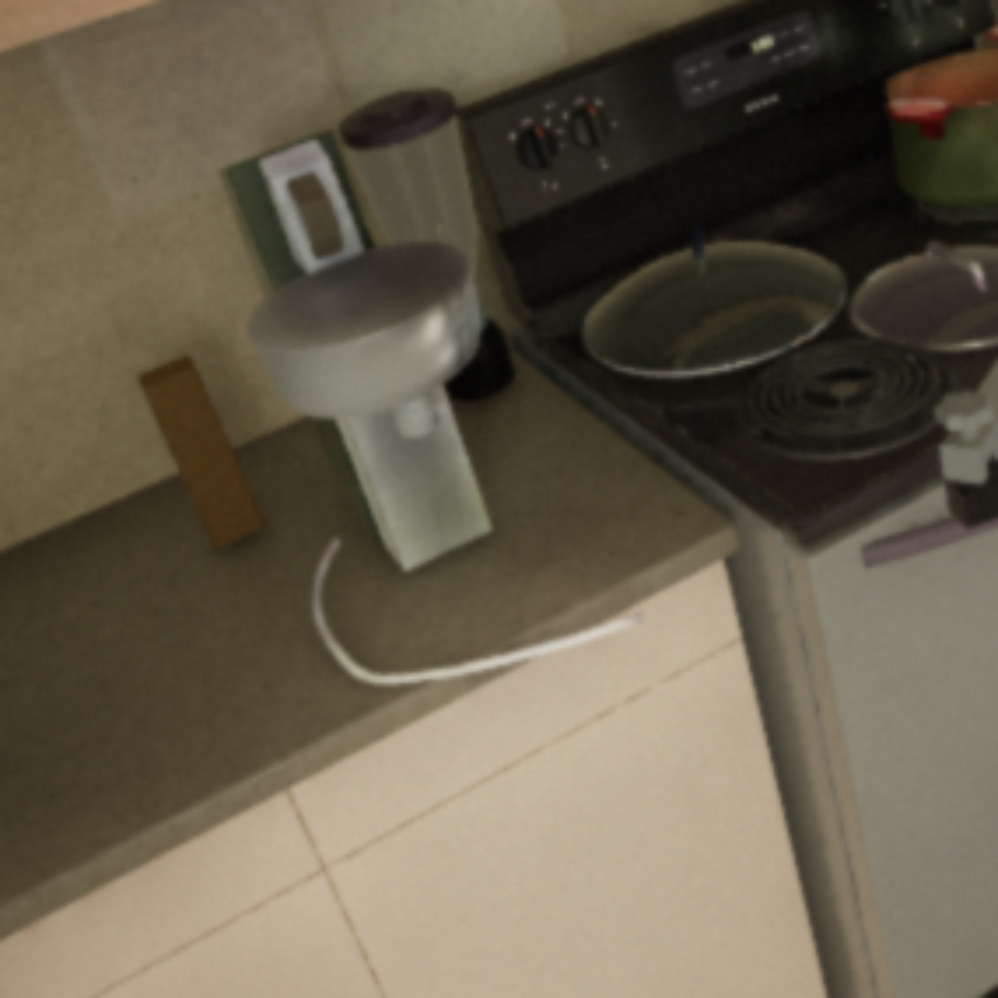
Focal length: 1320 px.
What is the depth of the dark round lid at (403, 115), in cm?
147.4
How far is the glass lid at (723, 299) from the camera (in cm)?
157.7
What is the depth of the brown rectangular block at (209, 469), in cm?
145.2
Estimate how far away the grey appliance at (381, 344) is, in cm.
130.5
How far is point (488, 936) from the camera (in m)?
1.34
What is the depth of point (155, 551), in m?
1.49
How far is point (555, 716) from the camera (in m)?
1.29
